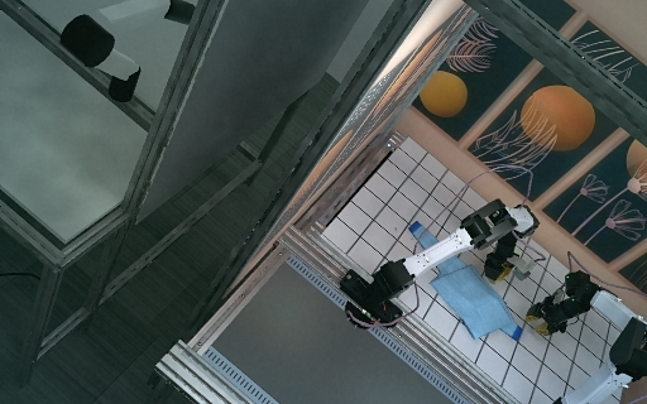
Input: What's the range from the camera to the spot at pixel (173, 287) in feet? Leave out the unit.
Output: 7.9
Input: How far back from the lens is the spot at pixel (199, 110) in feet? Leave out the unit.
Output: 4.8
Input: How far is the spot at pixel (565, 158) from where the picture was taken in feet? Leave out the unit.
Output: 7.0
Input: What depth does the camera see the spot at pixel (367, 157) at in feet? Leave out the unit.
Output: 7.5
Input: Between the spot at pixel (555, 34) and the spot at pixel (375, 304), which is at greater depth?
Output: spot at pixel (375, 304)
Input: Give me the depth of the spot at pixel (468, 292). Measure in feet. Leave out the unit.
Output: 6.5
